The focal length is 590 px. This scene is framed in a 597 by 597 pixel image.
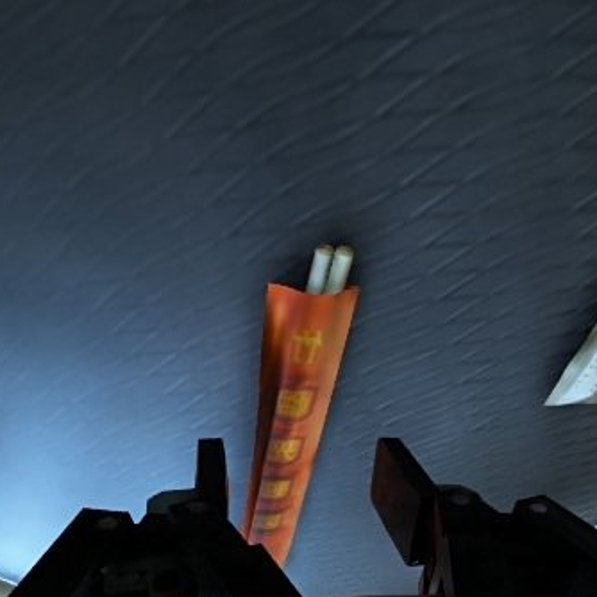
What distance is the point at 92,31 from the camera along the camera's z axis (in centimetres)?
11.1

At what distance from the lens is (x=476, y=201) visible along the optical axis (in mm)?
149

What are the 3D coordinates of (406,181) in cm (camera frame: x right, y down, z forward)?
(2.7, -2.9, 14.4)

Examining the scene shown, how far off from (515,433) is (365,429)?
0.210ft

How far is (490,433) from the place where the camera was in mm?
217

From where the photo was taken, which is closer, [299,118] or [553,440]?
[299,118]

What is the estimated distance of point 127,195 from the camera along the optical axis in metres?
0.138

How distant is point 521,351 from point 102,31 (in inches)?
6.15

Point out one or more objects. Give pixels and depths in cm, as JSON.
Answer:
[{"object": "red chopstick packet", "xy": [306, 356], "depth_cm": 17.1}]

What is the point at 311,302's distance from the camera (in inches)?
6.19

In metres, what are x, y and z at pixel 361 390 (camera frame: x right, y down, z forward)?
(0.021, 0.030, 0.193)

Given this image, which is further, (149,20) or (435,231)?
(435,231)

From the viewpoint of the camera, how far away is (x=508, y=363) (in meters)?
0.191

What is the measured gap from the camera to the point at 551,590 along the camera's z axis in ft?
0.401

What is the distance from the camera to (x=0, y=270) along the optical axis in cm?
14.7

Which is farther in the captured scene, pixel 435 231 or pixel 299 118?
pixel 435 231

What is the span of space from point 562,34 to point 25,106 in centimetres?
12.4

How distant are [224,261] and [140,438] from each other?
8.3 cm
